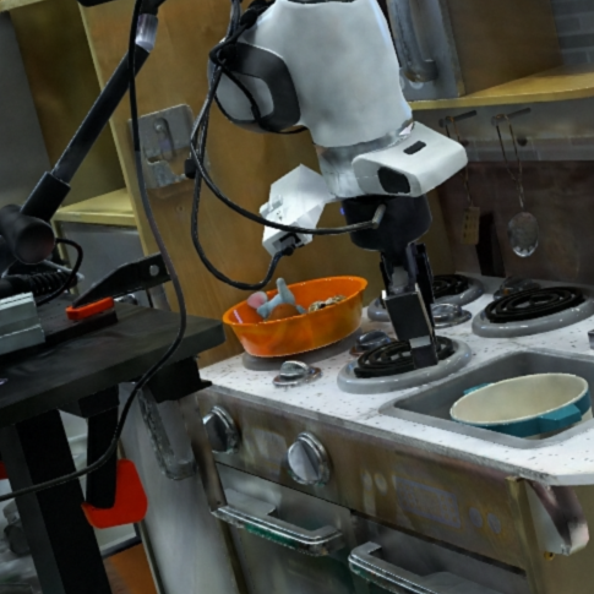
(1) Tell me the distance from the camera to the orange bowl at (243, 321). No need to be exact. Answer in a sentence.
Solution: Looking through the camera, the orange bowl at (243, 321) is about 179 cm away.
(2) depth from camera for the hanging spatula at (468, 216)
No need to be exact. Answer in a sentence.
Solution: The camera is separated from the hanging spatula at (468, 216) by 181 cm.
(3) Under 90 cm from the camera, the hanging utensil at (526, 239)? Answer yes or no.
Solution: No.
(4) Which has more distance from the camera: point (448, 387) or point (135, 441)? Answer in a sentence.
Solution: Ranking point (135, 441) and point (448, 387) by depth, the farther comes out as point (135, 441).
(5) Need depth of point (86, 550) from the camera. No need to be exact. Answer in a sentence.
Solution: Relative to the camera, point (86, 550) sits at a depth of 159 cm.
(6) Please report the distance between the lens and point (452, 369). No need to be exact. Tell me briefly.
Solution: The distance between the lens and point (452, 369) is 156 cm.
